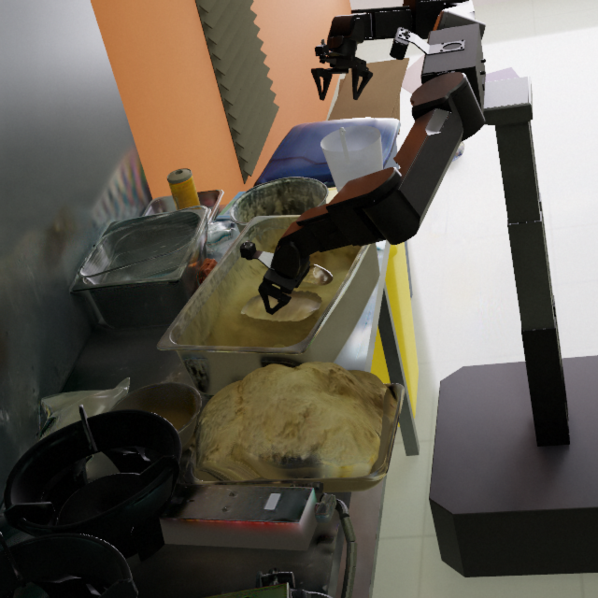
The z-distance from the camera to point <234, 394> is 1.99 m.
The camera's distance to point <185, 272> comes out to 2.52 m.
In this photo, of point <289, 386> and the rectangular grey container located at <173, 238>, the one closer to the camera is point <289, 386>.
Seen from the camera, point <212, 24> lies at a depth of 3.80 m.
Judging by eye, point <527, 542> is 2.71 m from the camera.
Seen from the camera, point <282, 337> lies at a depth of 2.35 m.
